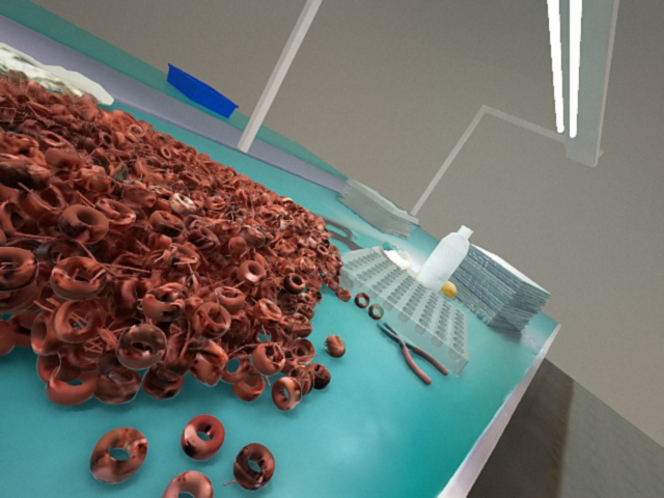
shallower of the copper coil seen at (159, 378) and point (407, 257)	the copper coil seen at (159, 378)
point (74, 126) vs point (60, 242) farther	point (74, 126)
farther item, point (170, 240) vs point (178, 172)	point (178, 172)
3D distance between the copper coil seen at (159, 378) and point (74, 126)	18.1 inches
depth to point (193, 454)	8.2 inches
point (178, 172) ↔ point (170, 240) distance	14.7 inches
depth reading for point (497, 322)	37.9 inches
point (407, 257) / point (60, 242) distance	29.5 inches
